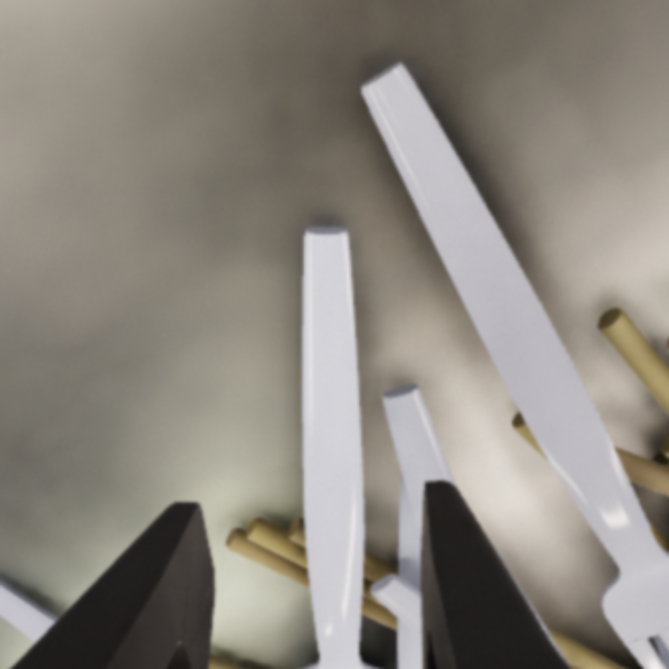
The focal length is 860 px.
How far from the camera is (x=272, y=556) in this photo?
0.537 ft

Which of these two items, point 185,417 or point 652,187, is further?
point 185,417

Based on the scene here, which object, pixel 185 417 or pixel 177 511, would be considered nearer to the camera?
pixel 177 511

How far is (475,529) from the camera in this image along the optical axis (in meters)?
0.077

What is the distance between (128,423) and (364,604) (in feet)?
0.199

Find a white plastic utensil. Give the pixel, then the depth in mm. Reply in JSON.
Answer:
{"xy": [447, 197], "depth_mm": 118}

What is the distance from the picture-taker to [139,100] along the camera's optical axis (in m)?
0.120

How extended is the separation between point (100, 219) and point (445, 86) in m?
0.053

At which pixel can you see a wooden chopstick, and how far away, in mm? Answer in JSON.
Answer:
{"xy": [239, 542], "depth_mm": 161}

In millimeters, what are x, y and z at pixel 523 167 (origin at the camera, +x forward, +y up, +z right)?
(122, 23, 26)

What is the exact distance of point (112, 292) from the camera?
0.449 feet

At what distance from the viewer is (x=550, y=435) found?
13.1 centimetres

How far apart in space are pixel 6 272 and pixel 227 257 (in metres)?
0.034

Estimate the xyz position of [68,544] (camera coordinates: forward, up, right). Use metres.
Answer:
(0.170, -0.042, -0.053)

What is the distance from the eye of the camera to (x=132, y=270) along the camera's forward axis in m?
0.135

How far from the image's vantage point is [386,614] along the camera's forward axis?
0.565ft

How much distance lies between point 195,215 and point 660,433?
8.7cm

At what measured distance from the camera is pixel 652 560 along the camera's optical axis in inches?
5.67

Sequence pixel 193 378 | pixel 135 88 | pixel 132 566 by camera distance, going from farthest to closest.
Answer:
pixel 193 378 > pixel 135 88 > pixel 132 566

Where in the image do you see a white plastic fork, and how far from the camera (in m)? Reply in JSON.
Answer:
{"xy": [330, 509], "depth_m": 0.146}
